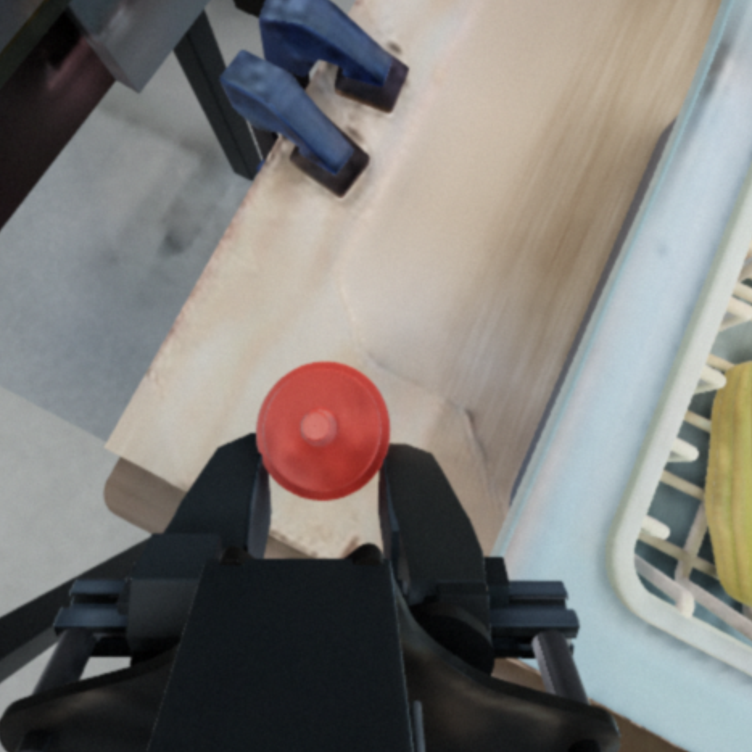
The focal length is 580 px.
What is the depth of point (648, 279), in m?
0.19
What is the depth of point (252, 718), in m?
0.06
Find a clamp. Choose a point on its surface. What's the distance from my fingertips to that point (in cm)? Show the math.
Where the fingertips would meet: pixel (324, 484), depth ≈ 15.6 cm
Clamp: pixel (366, 70), depth ≈ 28.0 cm
Ahead = object depth - fingertip depth = 28.0 - 15.6 = 12.4 cm
Right of the fingertips ≈ 1.2 cm
Down from the fingertips ≈ -16.3 cm
Straight-line distance = √(ahead² + right² + down²) = √(12.4² + 1.2² + (-16.3)²) = 20.5 cm
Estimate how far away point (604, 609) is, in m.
0.17
